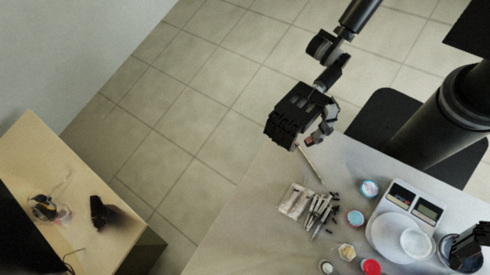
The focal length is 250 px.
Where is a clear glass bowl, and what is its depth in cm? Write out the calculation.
Position in the image: (424, 243)
Endpoints: (409, 255), (426, 231)
Size in the image = sqrt((426 - 409)^2 + (255 - 231)^2) = 29 px
Real size ≈ 8.1 cm
Depth = focal length * real size / size in the image = 250 * 8.1 / 29 = 69.8 cm
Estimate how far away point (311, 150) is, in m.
0.905
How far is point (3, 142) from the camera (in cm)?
161.4
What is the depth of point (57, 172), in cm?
144.6
